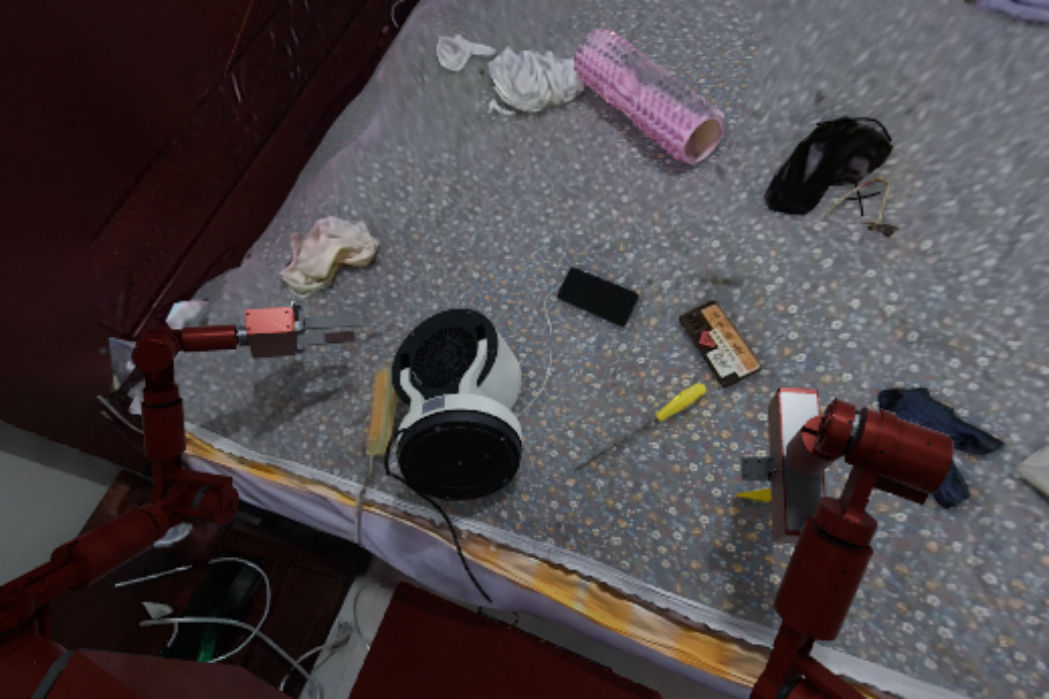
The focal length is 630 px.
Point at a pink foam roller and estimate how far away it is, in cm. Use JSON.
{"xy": [623, 85], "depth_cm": 129.7}
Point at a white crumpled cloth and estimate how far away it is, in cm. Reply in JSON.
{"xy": [540, 89], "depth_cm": 146.2}
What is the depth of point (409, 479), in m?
0.992
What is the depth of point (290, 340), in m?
1.084
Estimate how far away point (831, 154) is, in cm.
113.1
